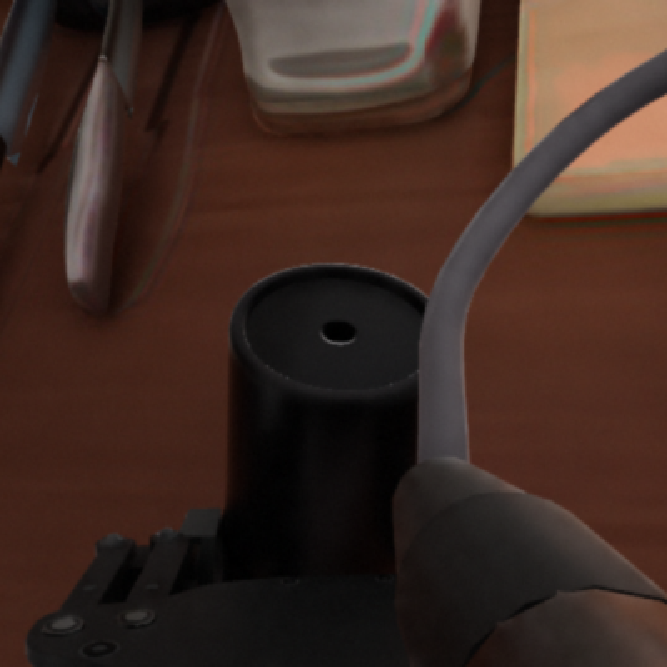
My fingers vs the silver handled utensil located at 85,205: how far apart, left to right in mm?
left: 91
how much further does the gripper need to advance to be level with the silver handled utensil located at 85,205
Give it in mm.
192
How much up or down, in tool terms, separates the jaws' aim from the silver handled utensil located at 85,205 in mm?
up: 83
